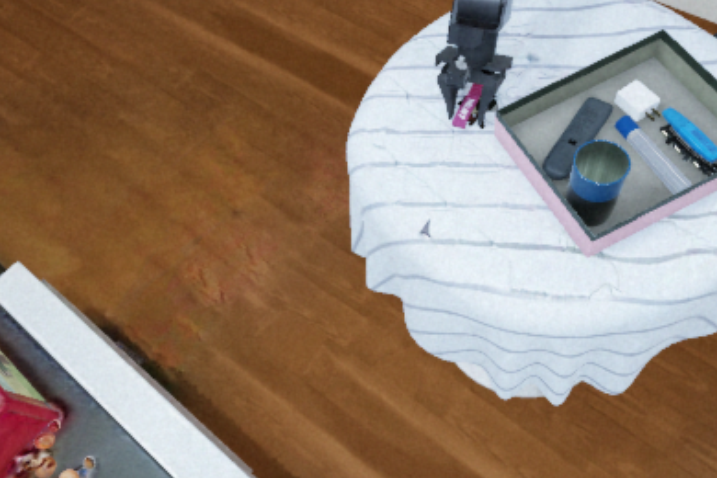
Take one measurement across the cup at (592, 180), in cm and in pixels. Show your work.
Physical span ≈ 6.8 cm
Endpoints: (571, 172), (621, 192)
Apparent span = sqrt((621 - 571)^2 + (192 - 172)^2) = 54 px
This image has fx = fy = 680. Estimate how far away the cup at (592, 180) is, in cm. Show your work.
Depth = focal length * physical span / apparent span = 680 * 6.8 / 54 = 85.6 cm
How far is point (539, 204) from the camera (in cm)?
95.7
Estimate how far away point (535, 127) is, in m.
1.018
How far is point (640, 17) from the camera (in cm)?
109.0
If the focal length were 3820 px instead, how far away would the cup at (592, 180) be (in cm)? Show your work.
Depth = focal length * physical span / apparent span = 3820 * 6.8 / 54 = 481.0 cm
